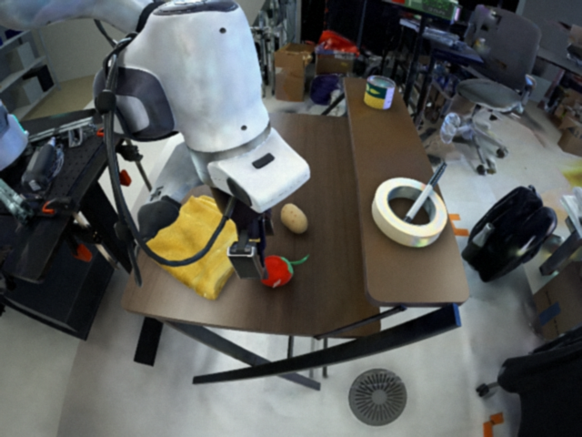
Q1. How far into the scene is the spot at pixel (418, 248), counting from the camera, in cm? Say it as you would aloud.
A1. thirty-nine centimetres

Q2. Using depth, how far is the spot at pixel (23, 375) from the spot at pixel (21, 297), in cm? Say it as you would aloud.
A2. forty-three centimetres

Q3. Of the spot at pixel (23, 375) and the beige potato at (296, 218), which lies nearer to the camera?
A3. the beige potato at (296, 218)

